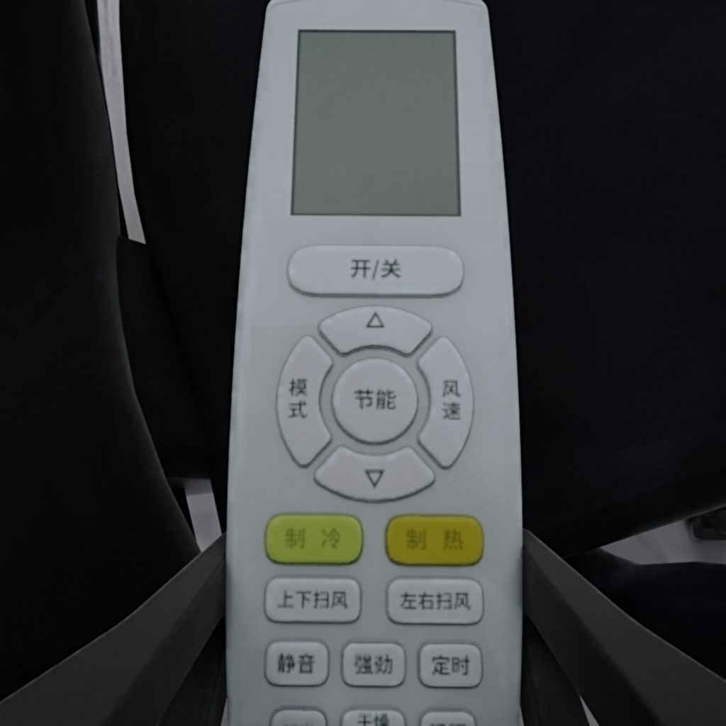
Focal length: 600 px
measured depth of the spot at pixel (412, 459) = 10.2 cm
the spot at pixel (412, 459) to the spot at pixel (210, 439) straight line = 25.8 cm
dist the spot at pixel (708, 8) to the spot at pixel (218, 682) = 46.5 cm
depth at the spot at pixel (210, 439) = 34.1 cm
further back: the spot at pixel (86, 296) or the spot at pixel (501, 130) = The spot at pixel (501, 130)
camera depth of the spot at pixel (218, 682) = 9.8 cm
viewer distance to the spot at pixel (93, 174) = 31.4 cm
the spot at pixel (501, 130) distance from the spot at pixel (93, 174) = 23.3 cm
